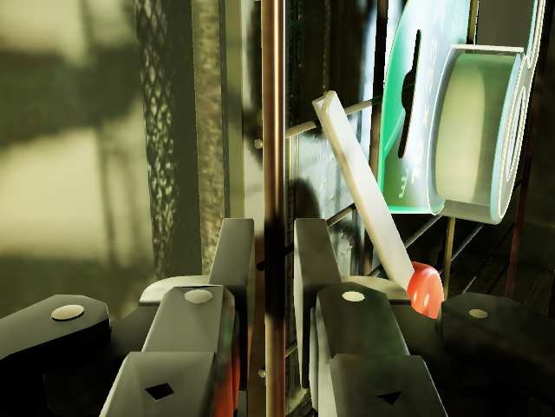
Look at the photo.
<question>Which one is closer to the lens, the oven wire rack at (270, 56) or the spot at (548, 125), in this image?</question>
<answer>the oven wire rack at (270, 56)</answer>
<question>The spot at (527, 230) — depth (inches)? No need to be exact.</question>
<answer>19 in</answer>
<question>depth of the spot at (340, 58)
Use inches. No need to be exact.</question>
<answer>12 in</answer>
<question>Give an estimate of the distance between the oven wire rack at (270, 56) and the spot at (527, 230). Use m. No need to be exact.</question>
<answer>0.43 m</answer>
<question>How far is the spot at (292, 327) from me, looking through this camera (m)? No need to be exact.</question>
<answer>0.30 m</answer>
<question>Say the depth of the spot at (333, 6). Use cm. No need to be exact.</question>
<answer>29 cm</answer>
